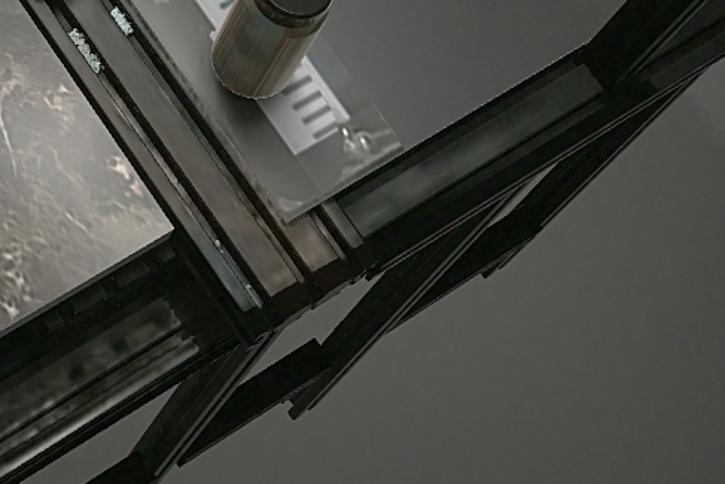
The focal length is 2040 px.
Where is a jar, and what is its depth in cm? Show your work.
Pixel: (273, 39)
Endpoints: (226, 15), (302, 60)
Apparent size = sqrt((302 - 226)**2 + (60 - 15)**2) = 88 px
Actual size ~ 5.1 cm
Depth = focal length * actual size / apparent size = 2040 * 5.1 / 88 = 118.2 cm
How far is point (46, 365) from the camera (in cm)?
118.5
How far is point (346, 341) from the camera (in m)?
1.79
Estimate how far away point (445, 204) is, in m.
1.23
